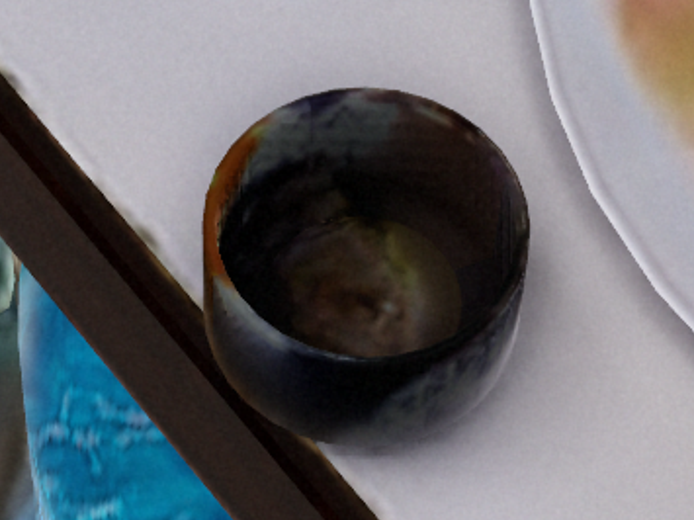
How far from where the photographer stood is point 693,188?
14.72 inches

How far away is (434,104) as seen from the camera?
14.40 inches

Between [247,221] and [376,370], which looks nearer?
[376,370]

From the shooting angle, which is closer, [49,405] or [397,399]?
[397,399]

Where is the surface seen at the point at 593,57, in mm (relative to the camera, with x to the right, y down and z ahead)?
(25, -21, 383)

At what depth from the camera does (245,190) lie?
14.53 inches

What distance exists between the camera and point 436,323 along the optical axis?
1.216 feet

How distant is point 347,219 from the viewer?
376 mm

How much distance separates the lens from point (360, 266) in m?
0.374

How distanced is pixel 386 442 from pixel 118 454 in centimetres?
26.3

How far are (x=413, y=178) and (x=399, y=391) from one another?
0.030 meters

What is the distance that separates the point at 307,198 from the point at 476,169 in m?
0.020

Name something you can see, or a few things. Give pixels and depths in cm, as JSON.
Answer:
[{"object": "loose black bottle cap", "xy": [401, 286], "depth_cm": 37.3}]

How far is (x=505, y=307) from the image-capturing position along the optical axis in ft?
1.165

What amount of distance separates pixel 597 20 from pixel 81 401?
26.2cm

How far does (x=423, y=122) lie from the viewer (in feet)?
1.206

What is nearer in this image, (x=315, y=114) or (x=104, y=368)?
(x=315, y=114)

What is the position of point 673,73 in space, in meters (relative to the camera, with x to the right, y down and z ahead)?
(0.033, -0.019, 0.377)
